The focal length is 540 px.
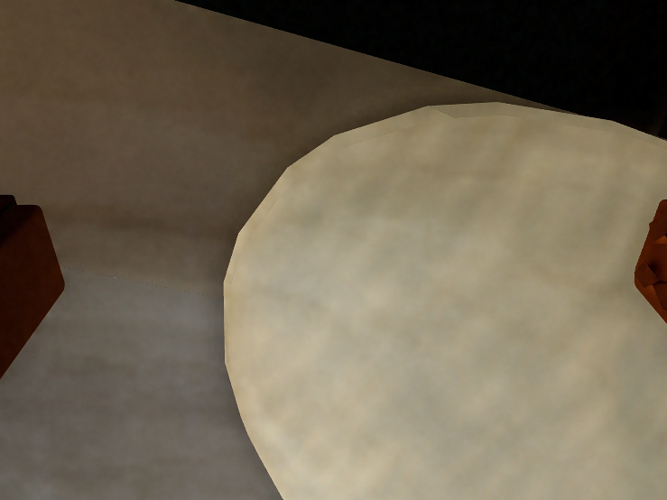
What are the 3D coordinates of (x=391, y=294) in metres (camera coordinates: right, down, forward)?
(0.009, 0.007, 0.085)

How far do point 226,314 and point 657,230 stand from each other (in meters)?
0.071

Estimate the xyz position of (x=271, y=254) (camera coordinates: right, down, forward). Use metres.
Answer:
(-0.011, 0.001, 0.093)

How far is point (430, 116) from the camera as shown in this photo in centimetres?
9.1

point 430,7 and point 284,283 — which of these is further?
point 430,7

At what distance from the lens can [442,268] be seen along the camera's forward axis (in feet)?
0.274

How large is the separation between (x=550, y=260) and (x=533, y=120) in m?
0.024

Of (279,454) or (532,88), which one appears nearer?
(279,454)

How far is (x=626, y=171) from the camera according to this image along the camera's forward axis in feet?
0.279

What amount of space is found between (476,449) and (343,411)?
0.022 metres

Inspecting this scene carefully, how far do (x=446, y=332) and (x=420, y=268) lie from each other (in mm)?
11

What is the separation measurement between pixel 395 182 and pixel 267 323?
33mm

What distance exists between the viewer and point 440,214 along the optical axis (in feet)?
0.276

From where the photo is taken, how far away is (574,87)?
0.630 metres

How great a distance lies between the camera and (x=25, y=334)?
6.0 cm

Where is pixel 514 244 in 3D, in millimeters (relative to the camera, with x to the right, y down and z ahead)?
(27, -1, 82)

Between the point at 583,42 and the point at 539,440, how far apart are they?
0.645 meters

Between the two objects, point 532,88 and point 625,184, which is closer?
point 625,184

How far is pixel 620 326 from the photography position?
0.271 feet

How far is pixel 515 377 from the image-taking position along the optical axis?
0.083m

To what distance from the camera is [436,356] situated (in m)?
0.084
